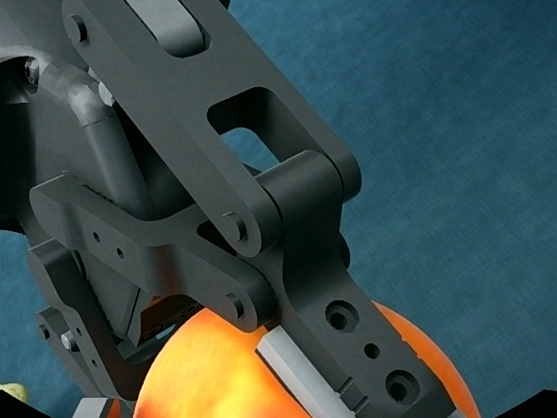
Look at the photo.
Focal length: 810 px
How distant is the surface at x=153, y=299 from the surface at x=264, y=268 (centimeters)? About 4.5 centimeters
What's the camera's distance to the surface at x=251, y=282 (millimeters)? About 143 millimeters
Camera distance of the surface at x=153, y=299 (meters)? About 0.180 meters
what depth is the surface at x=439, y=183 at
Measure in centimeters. About 48.5 centimeters
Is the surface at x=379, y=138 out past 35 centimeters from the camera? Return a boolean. True
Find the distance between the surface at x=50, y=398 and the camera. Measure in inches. About 24.4 inches
